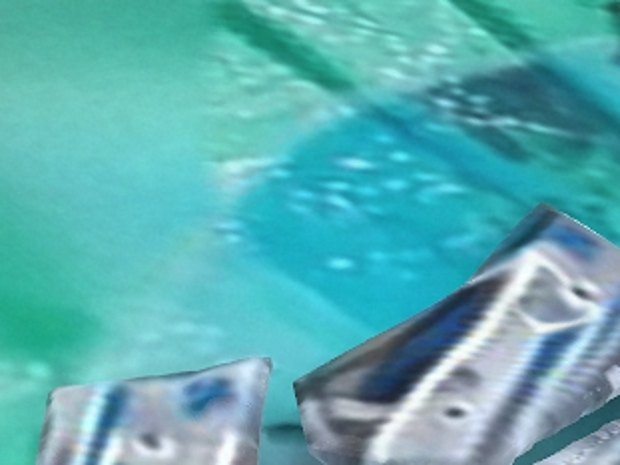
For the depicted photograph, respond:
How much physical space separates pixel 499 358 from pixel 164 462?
42 mm

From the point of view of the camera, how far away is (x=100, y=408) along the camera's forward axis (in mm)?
337

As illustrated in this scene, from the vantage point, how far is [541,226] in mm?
378

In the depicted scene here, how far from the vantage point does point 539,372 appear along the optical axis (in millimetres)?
352

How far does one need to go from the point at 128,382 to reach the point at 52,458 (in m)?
0.015

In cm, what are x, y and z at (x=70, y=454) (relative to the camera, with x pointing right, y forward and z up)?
(-2.3, 33.0, -2.1)

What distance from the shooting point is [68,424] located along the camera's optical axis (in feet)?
1.096

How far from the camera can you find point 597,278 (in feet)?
1.219

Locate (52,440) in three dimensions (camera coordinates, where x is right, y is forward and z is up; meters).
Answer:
(-0.025, 0.332, -0.020)

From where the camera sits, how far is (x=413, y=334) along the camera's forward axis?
1.173ft

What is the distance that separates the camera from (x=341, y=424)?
33.9 cm

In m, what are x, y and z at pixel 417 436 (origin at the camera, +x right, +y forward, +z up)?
(0.011, 0.338, -0.020)

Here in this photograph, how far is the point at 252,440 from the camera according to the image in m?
0.335

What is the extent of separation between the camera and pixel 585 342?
0.360m
